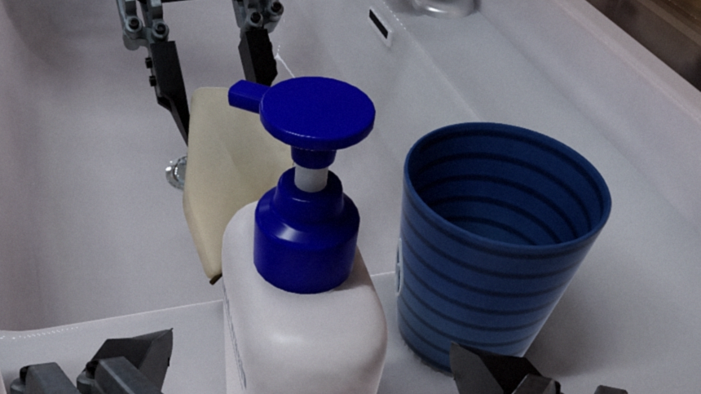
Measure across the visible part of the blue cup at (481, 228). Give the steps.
Real size ~ 11.2 cm
Edge pixels: (409, 347), (540, 133)
Apparent size = sqrt((540 - 409)**2 + (347 - 133)**2) = 251 px
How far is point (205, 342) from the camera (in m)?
0.353
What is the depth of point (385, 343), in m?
0.220
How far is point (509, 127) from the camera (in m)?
0.337
